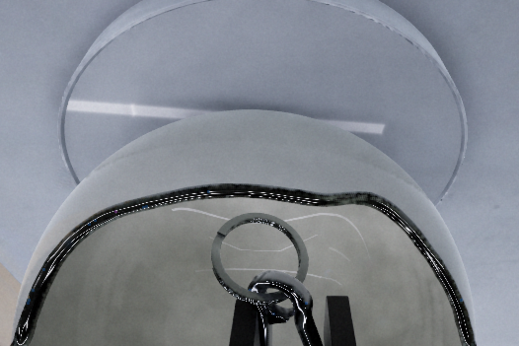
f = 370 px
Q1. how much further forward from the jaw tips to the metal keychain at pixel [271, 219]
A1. 18 mm.

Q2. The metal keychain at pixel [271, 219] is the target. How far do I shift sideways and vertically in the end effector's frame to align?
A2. Left by 6 mm, then up by 26 mm.

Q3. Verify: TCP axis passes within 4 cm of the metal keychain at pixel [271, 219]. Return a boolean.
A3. True

